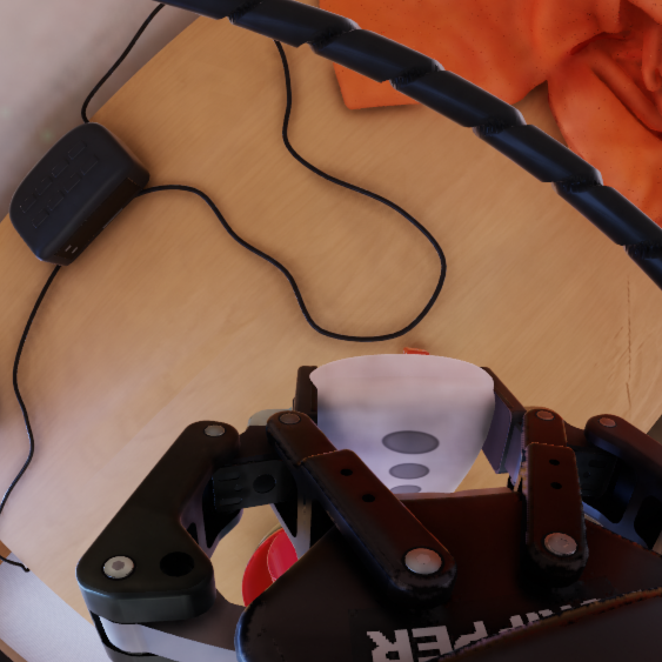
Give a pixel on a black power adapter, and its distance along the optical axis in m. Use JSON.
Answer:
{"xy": [65, 175], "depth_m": 0.265}

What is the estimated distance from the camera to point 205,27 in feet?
0.96

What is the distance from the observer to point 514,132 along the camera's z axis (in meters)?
0.08

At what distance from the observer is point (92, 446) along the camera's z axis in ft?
1.06

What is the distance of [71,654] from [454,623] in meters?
1.74

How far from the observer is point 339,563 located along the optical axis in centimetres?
7.7

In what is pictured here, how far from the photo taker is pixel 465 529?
8.6 cm

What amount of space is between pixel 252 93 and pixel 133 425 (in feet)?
0.81

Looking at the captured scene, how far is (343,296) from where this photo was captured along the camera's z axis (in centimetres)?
32.3

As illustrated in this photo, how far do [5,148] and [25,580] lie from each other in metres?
1.42

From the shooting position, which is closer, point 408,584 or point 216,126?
point 408,584

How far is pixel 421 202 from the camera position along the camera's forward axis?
31.8 centimetres

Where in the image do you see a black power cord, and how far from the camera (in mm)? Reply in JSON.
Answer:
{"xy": [353, 187], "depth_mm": 302}

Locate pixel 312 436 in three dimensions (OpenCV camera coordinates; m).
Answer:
(-0.004, 0.025, 0.112)

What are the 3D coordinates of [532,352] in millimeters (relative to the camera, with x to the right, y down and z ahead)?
(147, 17, 335)

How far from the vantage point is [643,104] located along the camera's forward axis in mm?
275

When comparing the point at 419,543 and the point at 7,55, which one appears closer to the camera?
the point at 419,543

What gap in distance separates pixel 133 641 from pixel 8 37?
30.8 cm

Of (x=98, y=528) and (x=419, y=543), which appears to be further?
(x=98, y=528)
